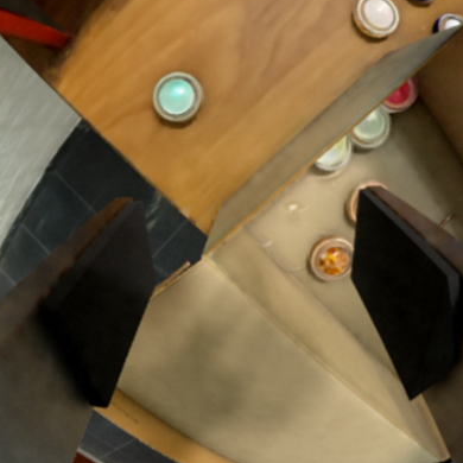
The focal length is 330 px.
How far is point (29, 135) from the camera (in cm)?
74.5
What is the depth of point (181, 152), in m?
0.259
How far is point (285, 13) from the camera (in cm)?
22.7
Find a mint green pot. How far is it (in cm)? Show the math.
Position in the image: (178, 97)
Edges: (151, 96), (198, 96)
Apparent size = 198 − 151 = 47 px
Physical size ≈ 3.5 cm
Depth = focal length × physical size / apparent size = 330 × 3.5 / 47 = 24.6 cm
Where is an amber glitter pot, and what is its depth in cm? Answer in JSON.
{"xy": [331, 267], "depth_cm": 25.6}
